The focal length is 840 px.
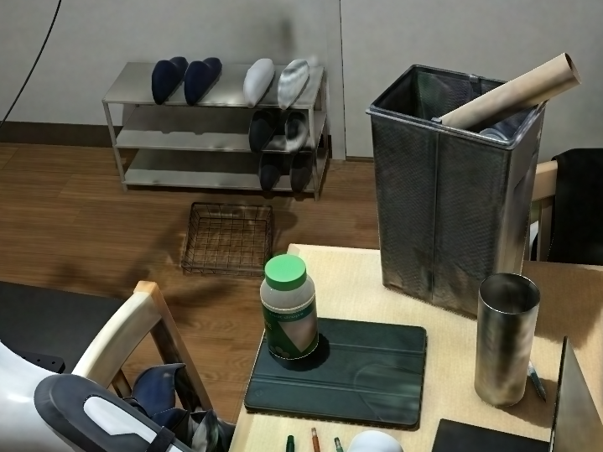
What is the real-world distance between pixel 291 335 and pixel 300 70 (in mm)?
1612

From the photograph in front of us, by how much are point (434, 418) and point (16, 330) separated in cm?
68.4

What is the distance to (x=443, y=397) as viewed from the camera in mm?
1229

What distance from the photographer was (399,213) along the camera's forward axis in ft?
4.215

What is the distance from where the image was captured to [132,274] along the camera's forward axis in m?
2.659

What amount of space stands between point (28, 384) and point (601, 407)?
0.855m

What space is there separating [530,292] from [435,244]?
190 millimetres

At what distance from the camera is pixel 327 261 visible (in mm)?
1477

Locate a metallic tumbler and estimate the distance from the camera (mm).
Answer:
(499,314), 1093 mm

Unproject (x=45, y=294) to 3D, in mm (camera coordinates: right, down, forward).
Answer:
(-438, 118, 1435)

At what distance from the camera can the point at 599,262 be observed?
1581mm

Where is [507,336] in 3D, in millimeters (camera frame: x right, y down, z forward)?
(272, 146, 1113)

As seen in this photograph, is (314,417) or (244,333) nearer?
(314,417)

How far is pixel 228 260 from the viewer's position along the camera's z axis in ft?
8.789

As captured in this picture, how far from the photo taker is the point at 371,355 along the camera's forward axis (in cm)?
128.4

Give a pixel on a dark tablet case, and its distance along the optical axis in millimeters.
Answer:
(386, 370), 1259 millimeters

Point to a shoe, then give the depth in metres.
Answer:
(266,170), 2.853 metres

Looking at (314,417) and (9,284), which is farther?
(9,284)

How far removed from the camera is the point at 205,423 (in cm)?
117.3

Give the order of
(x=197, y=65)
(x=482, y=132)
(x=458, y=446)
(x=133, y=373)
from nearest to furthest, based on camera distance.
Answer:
1. (x=458, y=446)
2. (x=482, y=132)
3. (x=133, y=373)
4. (x=197, y=65)
